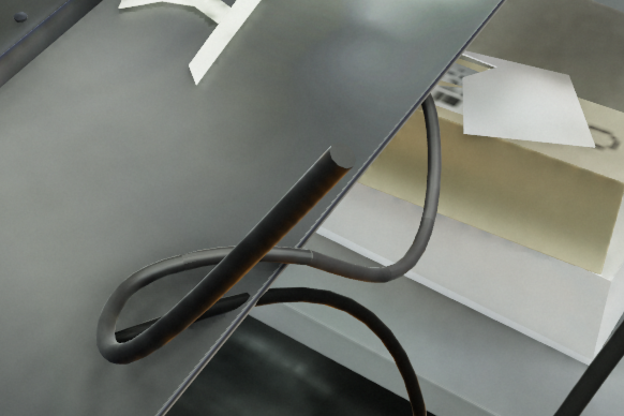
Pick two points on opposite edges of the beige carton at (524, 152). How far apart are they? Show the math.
Physical size ≈ 14.8 cm
Endpoints: (501, 237), (548, 70)
Size in pixels = √((548 − 501)² + (237 − 70)²) = 173 px
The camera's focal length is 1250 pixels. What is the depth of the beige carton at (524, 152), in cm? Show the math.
Distance = focal length × physical size ÷ size in pixels = 1250 × 14.8 ÷ 173 = 106.9 cm
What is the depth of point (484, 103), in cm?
105.0
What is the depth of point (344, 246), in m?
1.26
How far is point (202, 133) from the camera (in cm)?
47.0
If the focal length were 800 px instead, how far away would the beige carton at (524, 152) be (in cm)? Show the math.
Distance = focal length × physical size ÷ size in pixels = 800 × 14.8 ÷ 173 = 68.4 cm
